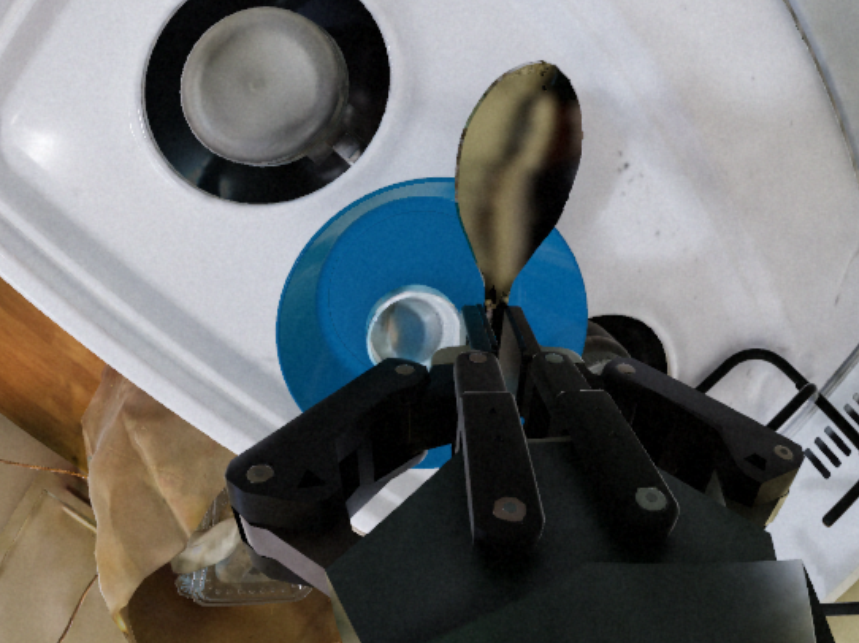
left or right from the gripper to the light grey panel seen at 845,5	right
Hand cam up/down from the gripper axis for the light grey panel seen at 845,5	up
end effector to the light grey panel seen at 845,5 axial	5.1 centimetres
